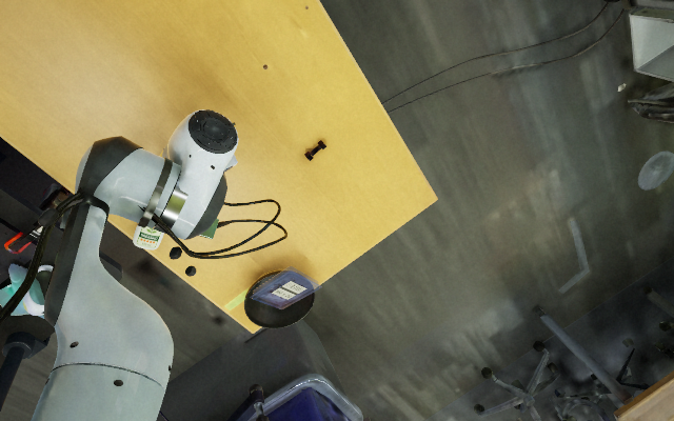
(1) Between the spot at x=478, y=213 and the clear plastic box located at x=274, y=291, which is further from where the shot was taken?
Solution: The spot at x=478, y=213.
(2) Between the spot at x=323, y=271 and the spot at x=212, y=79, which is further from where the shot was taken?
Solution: The spot at x=323, y=271.
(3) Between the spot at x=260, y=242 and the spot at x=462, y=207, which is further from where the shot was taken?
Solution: The spot at x=462, y=207.
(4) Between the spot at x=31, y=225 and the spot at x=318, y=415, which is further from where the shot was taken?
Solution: The spot at x=318, y=415.
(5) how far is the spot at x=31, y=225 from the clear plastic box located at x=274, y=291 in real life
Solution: ~0.493 meters.
